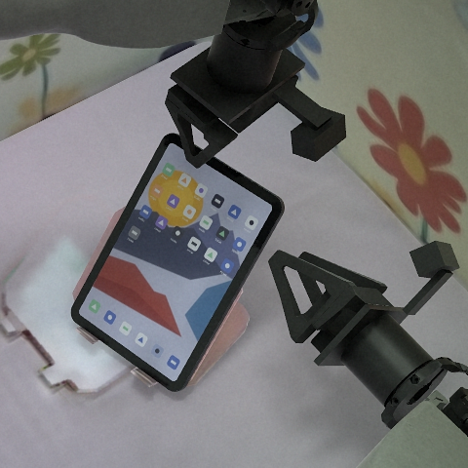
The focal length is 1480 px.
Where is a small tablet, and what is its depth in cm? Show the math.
Position in the image: (171, 277)
Opposite edges: (121, 355), (229, 165)
Span in pixels = √((229 − 121)² + (355 − 165)²) = 219 px
Physical span ≈ 20.3 cm
Distance = focal length × physical span / span in pixels = 1480 × 20.3 / 219 = 137.2 cm
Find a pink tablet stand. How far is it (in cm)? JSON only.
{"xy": [225, 338], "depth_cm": 139.3}
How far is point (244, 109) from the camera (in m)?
1.215
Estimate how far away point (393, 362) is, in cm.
120.9
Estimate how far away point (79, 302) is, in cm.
139.5
